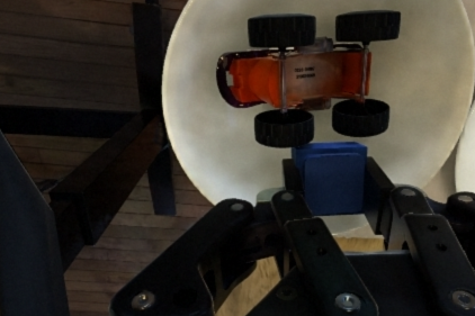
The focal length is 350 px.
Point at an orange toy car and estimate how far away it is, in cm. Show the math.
Position in the image: (289, 86)
Edges: (217, 83), (370, 77)
Size in the image = √((370 - 217)² + (83 - 77)²) = 153 px
Physical size ≈ 7.3 cm
Depth = focal length × physical size / size in the image = 350 × 7.3 / 153 = 16.7 cm
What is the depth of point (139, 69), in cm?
92.0
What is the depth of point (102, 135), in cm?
100.6
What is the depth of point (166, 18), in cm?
98.5
